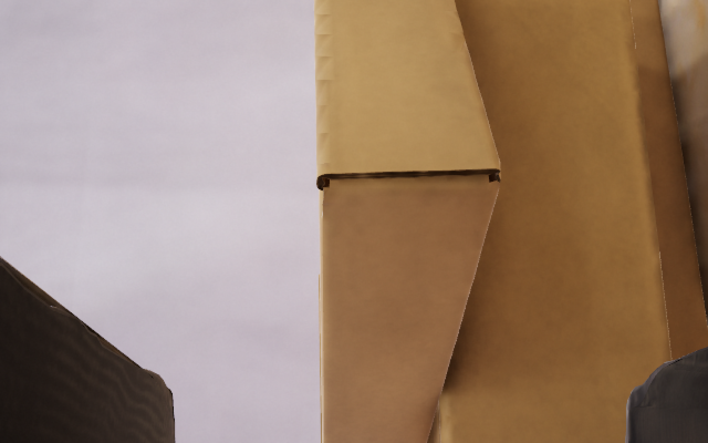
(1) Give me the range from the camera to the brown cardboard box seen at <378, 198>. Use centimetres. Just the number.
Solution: 11.1
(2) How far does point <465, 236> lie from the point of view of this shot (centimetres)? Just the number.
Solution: 12.0
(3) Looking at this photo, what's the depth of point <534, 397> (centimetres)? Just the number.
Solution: 16.8
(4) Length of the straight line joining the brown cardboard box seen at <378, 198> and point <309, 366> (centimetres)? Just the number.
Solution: 47.4
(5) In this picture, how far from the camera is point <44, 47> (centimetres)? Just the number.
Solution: 61.5
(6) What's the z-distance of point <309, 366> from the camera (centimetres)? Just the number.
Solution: 56.5
